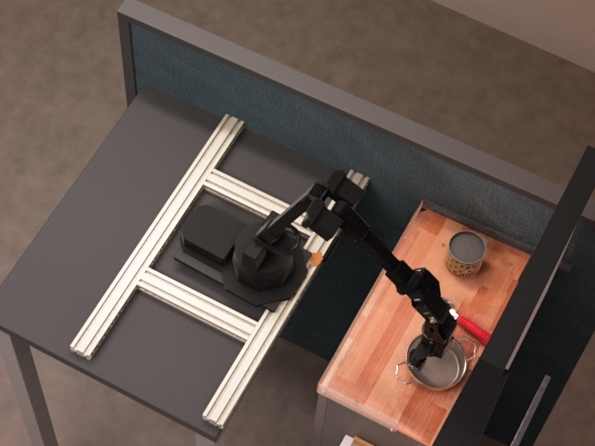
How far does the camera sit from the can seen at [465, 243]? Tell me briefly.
2.59 meters, roughly.
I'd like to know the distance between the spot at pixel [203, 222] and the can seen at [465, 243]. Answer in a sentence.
It comes to 0.48 meters.
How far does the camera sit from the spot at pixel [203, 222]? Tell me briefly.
Roughly 2.59 meters from the viewpoint.
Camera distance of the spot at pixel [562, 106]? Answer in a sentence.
I'd say 3.89 meters.
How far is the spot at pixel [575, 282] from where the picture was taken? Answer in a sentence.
The depth is 2.65 meters.
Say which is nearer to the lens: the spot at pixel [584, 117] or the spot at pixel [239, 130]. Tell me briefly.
Looks like the spot at pixel [239, 130].
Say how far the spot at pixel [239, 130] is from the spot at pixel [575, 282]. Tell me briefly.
roughly 0.70 meters
